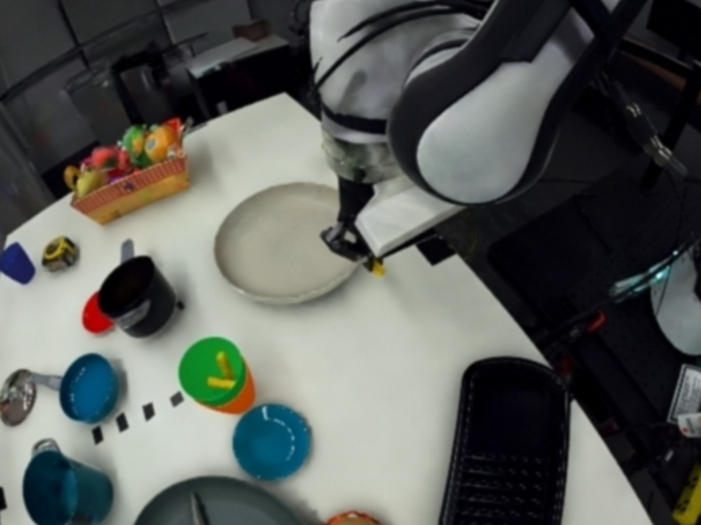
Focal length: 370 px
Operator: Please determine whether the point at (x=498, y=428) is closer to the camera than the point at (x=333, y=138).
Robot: nope
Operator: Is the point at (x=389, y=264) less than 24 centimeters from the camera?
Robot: nope
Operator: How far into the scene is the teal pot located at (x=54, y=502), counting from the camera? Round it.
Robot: about 33 centimeters
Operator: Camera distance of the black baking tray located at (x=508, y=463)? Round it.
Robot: about 38 centimeters
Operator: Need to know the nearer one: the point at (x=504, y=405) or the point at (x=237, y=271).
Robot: the point at (x=504, y=405)
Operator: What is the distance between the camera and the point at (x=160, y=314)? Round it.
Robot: about 49 centimeters
